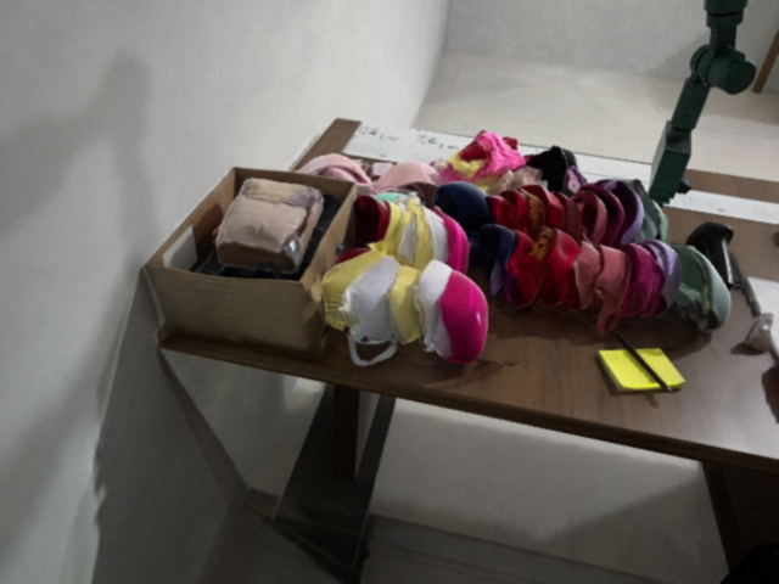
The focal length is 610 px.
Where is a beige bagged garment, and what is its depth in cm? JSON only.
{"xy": [282, 235], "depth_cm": 87.8}
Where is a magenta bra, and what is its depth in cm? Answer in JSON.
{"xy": [460, 321], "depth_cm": 84.2}
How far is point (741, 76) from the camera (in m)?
0.954
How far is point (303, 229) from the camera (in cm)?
91.4
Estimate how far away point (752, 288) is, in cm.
107.5
